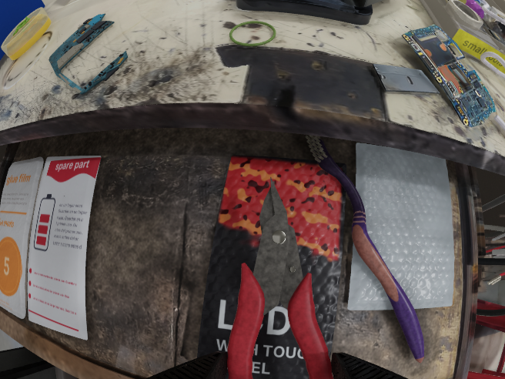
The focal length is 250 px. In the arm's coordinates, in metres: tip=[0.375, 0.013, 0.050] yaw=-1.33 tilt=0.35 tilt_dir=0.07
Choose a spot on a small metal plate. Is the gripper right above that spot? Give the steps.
Small metal plate: at (396, 78)
Where the gripper would land: (276, 335)
Error right in the image ≈ 0.062 m
Error up in the image ≈ 0.143 m
Image right, in the arm's axes = (cos(yaw), sin(yaw)) = (cos(-1.33), sin(-1.33)) = (0.238, -0.971)
Image up, in the arm's axes = (-sin(yaw), cos(yaw)) = (0.971, 0.238)
Move = error right × image right + error up × image up = 0.062 × (0.238, -0.971) + 0.143 × (0.971, 0.238) = (0.154, -0.026) m
New position = tip + move = (0.375, 0.013) + (0.154, -0.026) = (0.529, -0.013) m
Distance to move = √(0.154² + (-0.026)²) = 0.156 m
Lined up (within 0.02 m)? 0.156 ≥ 0.02, so no
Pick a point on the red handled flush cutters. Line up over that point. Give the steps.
Red handled flush cutters: at (280, 273)
Where the gripper would land: (276, 335)
Error right in the image ≈ 0.001 m
Error up in the image ≈ 0.045 m
Image right, in the arm's axes = (cos(yaw), sin(yaw)) = (cos(-1.33), sin(-1.33)) = (0.238, -0.971)
Image up, in the arm's axes = (-sin(yaw), cos(yaw)) = (0.971, 0.238)
Move = error right × image right + error up × image up = 0.001 × (0.238, -0.971) + 0.045 × (0.971, 0.238) = (0.044, 0.010) m
New position = tip + move = (0.375, 0.013) + (0.044, 0.010) = (0.419, 0.023) m
Distance to move = √(0.044² + 0.010²) = 0.045 m
Lined up before the move (within 0.02 m)? 0.045 ≥ 0.02, so no
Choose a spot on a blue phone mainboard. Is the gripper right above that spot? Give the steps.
Blue phone mainboard: at (454, 82)
Where the gripper would land: (276, 335)
Error right in the image ≈ 0.105 m
Error up in the image ≈ 0.149 m
Image right, in the arm's axes = (cos(yaw), sin(yaw)) = (cos(-1.33), sin(-1.33)) = (0.238, -0.971)
Image up, in the arm's axes = (-sin(yaw), cos(yaw)) = (0.971, 0.238)
Move = error right × image right + error up × image up = 0.105 × (0.238, -0.971) + 0.149 × (0.971, 0.238) = (0.170, -0.066) m
New position = tip + move = (0.375, 0.013) + (0.170, -0.066) = (0.545, -0.053) m
Distance to move = √(0.170² + (-0.066)²) = 0.182 m
Lined up (within 0.02 m)? 0.182 ≥ 0.02, so no
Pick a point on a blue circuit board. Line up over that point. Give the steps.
Blue circuit board: at (65, 55)
Where the gripper would land: (276, 335)
Error right in the image ≈ -0.166 m
Error up in the image ≈ 0.188 m
Image right, in the arm's axes = (cos(yaw), sin(yaw)) = (cos(-1.33), sin(-1.33)) = (0.238, -0.971)
Image up, in the arm's axes = (-sin(yaw), cos(yaw)) = (0.971, 0.238)
Move = error right × image right + error up × image up = -0.166 × (0.238, -0.971) + 0.188 × (0.971, 0.238) = (0.143, 0.206) m
New position = tip + move = (0.375, 0.013) + (0.143, 0.206) = (0.518, 0.219) m
Distance to move = √(0.143² + 0.206²) = 0.251 m
Lined up before the move (within 0.02 m)? 0.251 ≥ 0.02, so no
